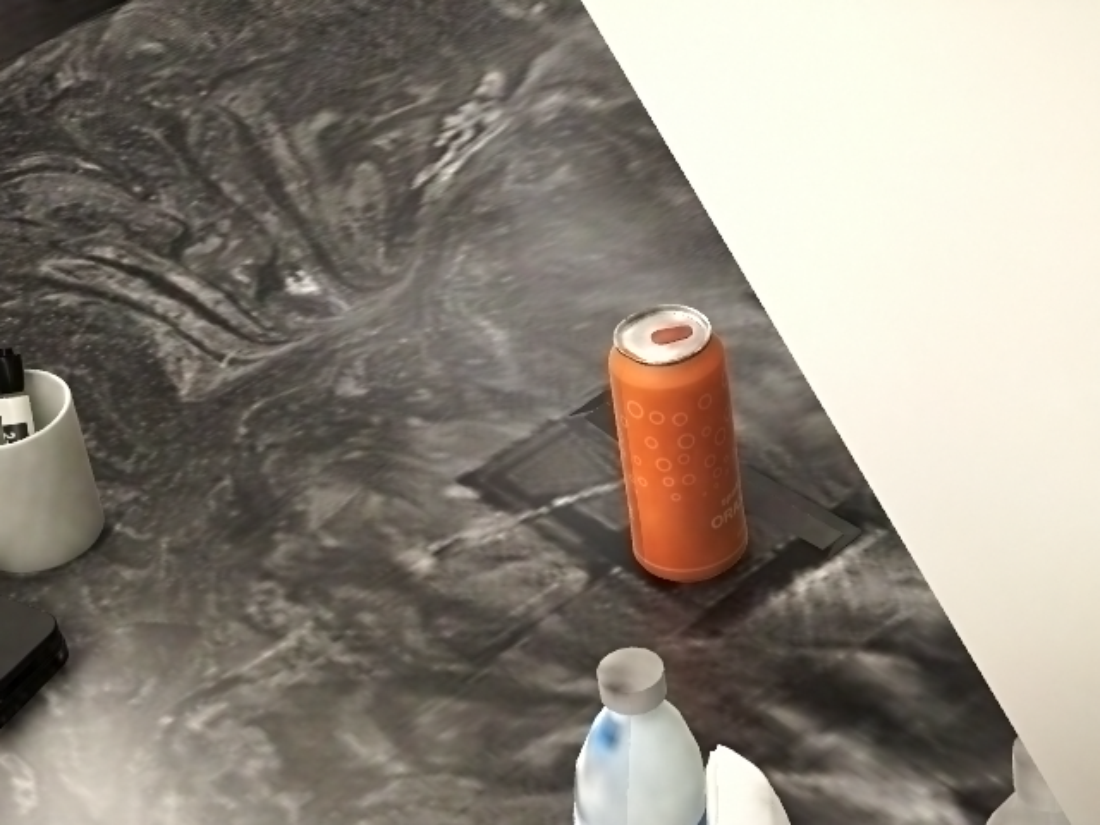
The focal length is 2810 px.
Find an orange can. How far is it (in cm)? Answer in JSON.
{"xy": [684, 475], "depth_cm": 155.9}
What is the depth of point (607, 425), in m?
1.747
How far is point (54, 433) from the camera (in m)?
1.658
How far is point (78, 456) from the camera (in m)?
1.685
